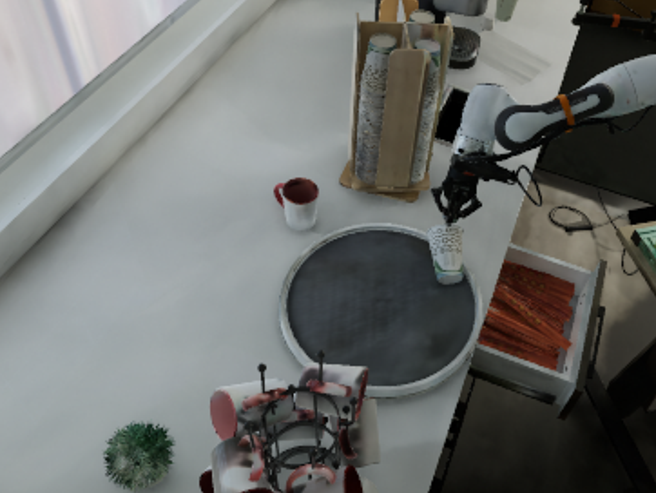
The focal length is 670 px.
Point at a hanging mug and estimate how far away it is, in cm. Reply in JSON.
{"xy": [231, 486], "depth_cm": 95.1}
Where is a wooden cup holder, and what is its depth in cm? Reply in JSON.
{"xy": [410, 84], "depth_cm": 151.1}
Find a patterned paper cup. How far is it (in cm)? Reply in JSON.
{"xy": [441, 249], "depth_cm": 155.0}
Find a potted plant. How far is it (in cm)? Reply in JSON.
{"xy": [142, 459], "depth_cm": 114.4}
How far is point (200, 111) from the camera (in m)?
1.911
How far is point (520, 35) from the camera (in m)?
2.387
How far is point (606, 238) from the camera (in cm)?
295.5
